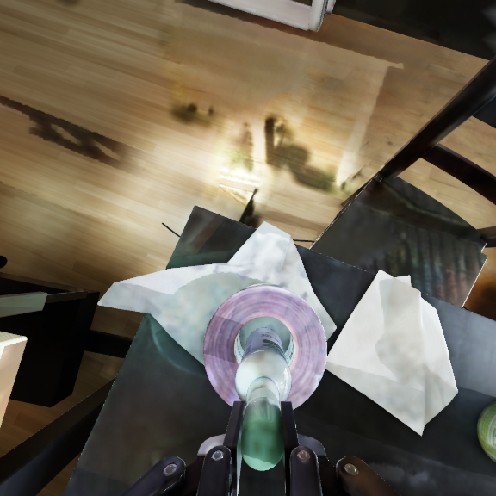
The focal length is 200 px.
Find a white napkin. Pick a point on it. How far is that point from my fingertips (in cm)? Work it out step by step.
Where the fingertips would meet: pixel (262, 416), depth ≈ 13.1 cm
White napkin: pixel (381, 367), depth ≈ 28.2 cm
Ahead = object depth - fingertip depth = 28.2 - 13.1 = 15.1 cm
Right of the fingertips ≈ 16.5 cm
Down from the fingertips ≈ 5.7 cm
Total distance = √(ahead² + right² + down²) = √(15.1² + 16.5² + 5.7²) = 23.1 cm
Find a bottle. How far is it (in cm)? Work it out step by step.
Location: (263, 374)
Edges: (238, 366), (290, 369)
Span in pixels = √((290 - 238)² + (369 - 366)²) = 52 px
Actual span ≈ 4.5 cm
Distance = focal length × actual span / span in pixels = 200 × 4.5 / 52 = 17.3 cm
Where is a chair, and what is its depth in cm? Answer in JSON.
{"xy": [368, 237], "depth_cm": 61.0}
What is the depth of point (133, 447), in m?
0.280
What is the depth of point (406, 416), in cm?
28.0
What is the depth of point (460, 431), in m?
0.281
